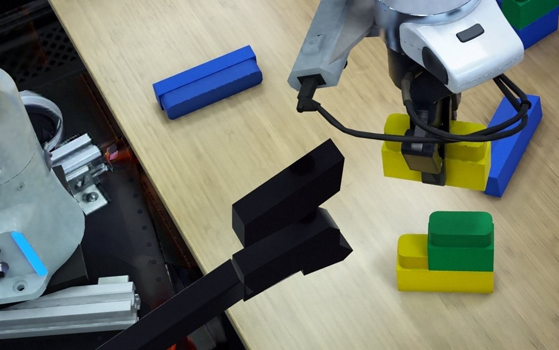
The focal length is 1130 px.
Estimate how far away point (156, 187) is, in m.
1.291
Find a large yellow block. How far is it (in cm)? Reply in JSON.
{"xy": [439, 281], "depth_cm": 113.0}
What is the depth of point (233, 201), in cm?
125.6
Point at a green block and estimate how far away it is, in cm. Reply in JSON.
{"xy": [448, 249], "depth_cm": 108.7}
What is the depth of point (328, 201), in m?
1.239
